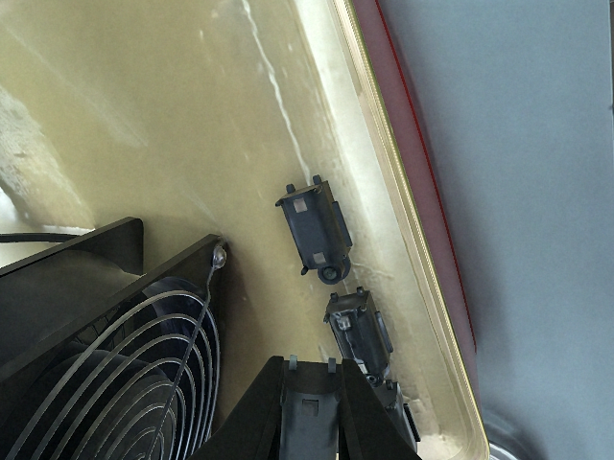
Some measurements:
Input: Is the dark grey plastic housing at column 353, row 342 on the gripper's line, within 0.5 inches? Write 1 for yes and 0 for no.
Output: 0
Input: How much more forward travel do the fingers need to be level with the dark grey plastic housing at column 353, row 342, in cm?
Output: Close to 3.5 centimeters.
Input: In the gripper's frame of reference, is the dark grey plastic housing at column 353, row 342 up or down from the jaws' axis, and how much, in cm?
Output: Shift 2.0 centimeters down.
